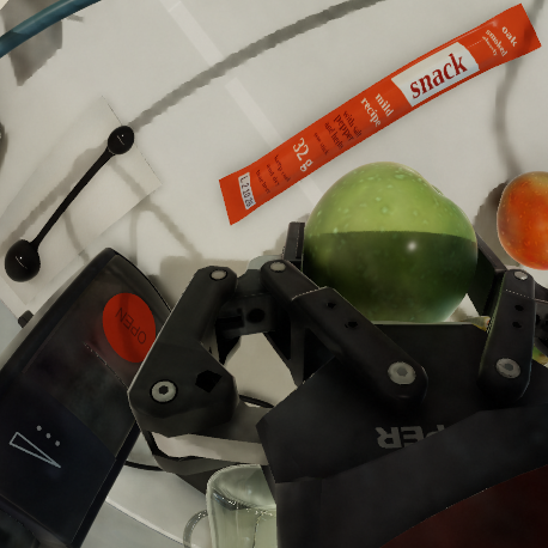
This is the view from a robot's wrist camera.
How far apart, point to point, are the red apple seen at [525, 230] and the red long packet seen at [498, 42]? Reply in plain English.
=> Taking depth into account, the red apple seen at [525, 230] and the red long packet seen at [498, 42] are 12.6 centimetres apart.
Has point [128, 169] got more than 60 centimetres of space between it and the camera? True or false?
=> false
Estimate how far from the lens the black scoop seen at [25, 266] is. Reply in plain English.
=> The black scoop seen at [25, 266] sits 30.8 centimetres from the camera.
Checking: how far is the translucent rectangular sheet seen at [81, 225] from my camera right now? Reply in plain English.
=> The depth of the translucent rectangular sheet seen at [81, 225] is 29.7 centimetres.
